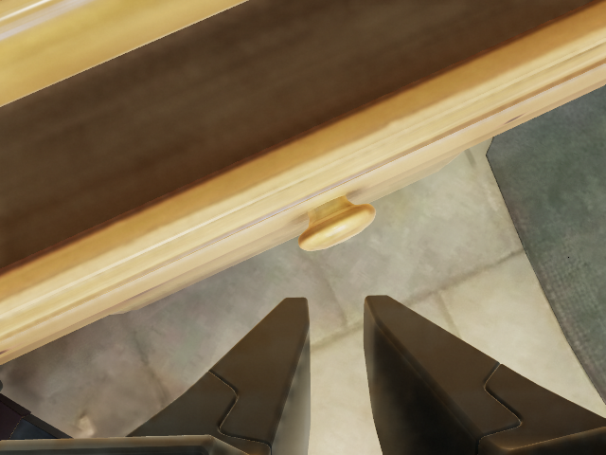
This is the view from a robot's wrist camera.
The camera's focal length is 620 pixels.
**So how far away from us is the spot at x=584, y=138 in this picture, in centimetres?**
Approx. 103.4 cm.

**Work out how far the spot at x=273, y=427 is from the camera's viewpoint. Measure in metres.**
Approx. 0.061 m.

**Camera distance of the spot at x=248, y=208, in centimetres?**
Approx. 24.2 cm.

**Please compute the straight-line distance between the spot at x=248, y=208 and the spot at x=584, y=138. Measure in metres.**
Approx. 0.944 m.

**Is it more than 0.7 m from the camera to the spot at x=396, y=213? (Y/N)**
Y.

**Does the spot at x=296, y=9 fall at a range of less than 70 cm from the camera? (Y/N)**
Y.

